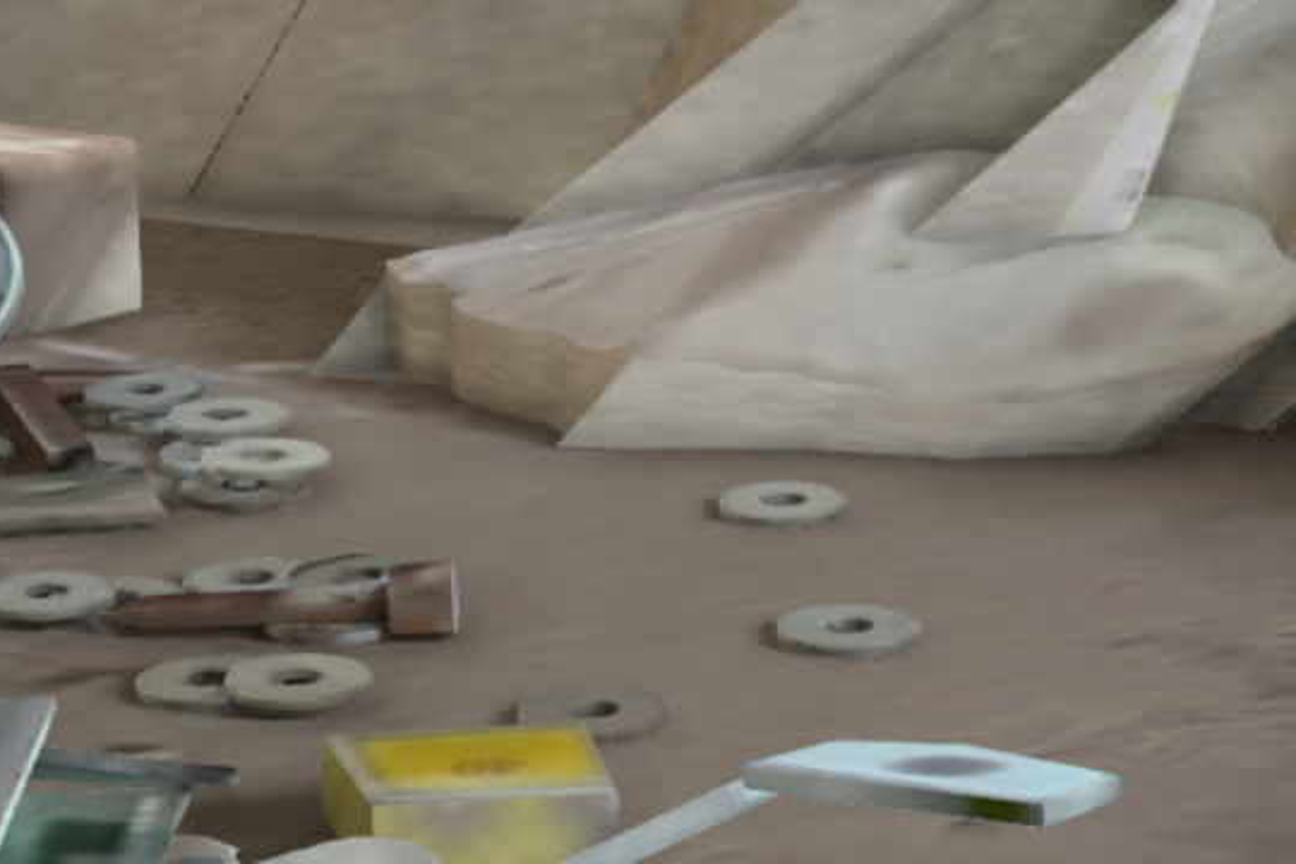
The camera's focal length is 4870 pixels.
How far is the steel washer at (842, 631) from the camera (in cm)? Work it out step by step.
Actual size ≈ 2.7 cm
Edges: (775, 631), (919, 631)
Size in the image = 919 - 775 = 144 px
Distance = focal length * actual size / size in the image = 4870 * 2.7 / 144 = 91.3 cm
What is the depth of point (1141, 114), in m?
1.05
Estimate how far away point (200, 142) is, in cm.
127.4
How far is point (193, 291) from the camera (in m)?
1.18
